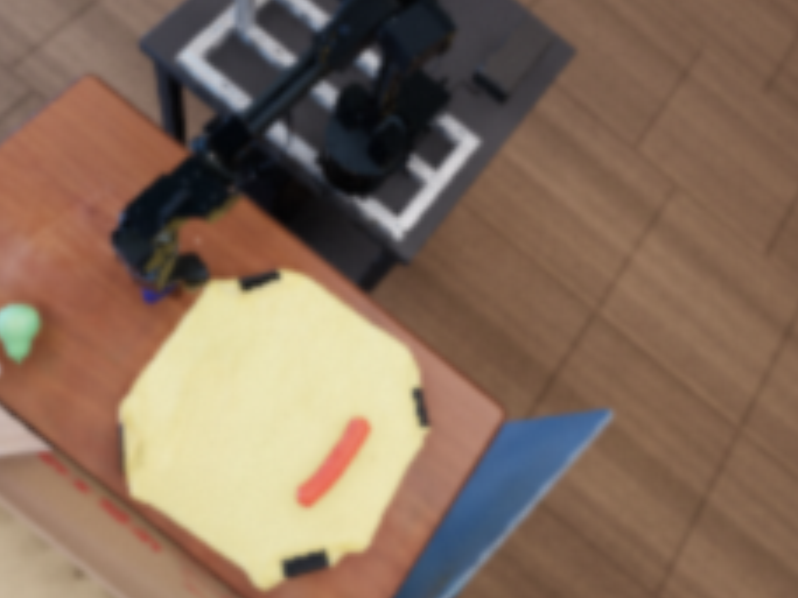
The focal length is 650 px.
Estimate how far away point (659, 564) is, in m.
1.600
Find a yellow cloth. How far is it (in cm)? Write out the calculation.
Location: (281, 337)
Edges: (196, 538), (360, 318)
Apparent size = sqrt((360 - 196)^2 + (538 - 318)^2) = 274 px
True size ≈ 29.4 cm
Distance = focal length * true size / apparent size = 650 * 29.4 / 274 = 69.7 cm
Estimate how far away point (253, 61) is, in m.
0.902
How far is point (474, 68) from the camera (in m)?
0.982
